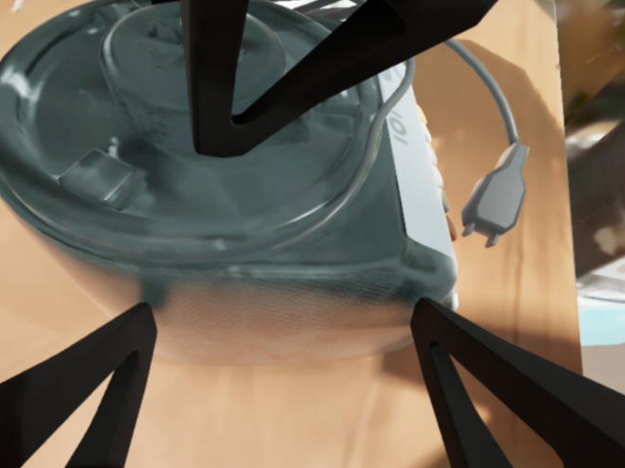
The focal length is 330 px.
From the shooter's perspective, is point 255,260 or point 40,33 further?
point 40,33

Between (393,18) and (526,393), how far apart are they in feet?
0.275

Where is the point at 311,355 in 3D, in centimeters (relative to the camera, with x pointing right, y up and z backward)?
(-0.1, -6.0, -16.1)

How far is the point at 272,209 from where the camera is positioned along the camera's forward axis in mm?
95

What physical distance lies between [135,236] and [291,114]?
0.054 metres

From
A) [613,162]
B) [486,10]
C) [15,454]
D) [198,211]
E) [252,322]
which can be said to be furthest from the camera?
[613,162]

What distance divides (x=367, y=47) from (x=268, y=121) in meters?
0.032

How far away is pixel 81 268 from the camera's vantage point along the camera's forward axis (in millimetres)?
94

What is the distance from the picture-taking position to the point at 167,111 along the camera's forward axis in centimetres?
9.3

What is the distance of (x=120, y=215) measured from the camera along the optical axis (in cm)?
8.7

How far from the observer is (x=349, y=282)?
0.322ft

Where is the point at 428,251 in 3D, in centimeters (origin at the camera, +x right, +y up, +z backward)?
(3.7, -0.6, -10.9)

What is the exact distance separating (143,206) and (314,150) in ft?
0.185

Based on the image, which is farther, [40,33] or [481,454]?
[40,33]

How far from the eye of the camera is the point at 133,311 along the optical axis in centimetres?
9.5

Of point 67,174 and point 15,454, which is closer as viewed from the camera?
point 15,454

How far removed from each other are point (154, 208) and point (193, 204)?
0.011m

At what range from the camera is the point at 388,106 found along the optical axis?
120 mm

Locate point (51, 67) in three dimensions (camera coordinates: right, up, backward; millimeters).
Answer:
(-90, 57, -115)

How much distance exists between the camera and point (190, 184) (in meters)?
0.099

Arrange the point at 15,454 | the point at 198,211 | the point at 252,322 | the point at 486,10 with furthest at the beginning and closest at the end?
1. the point at 252,322
2. the point at 198,211
3. the point at 486,10
4. the point at 15,454

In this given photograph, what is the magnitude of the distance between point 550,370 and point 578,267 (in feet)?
1.672

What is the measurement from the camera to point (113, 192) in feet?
0.291
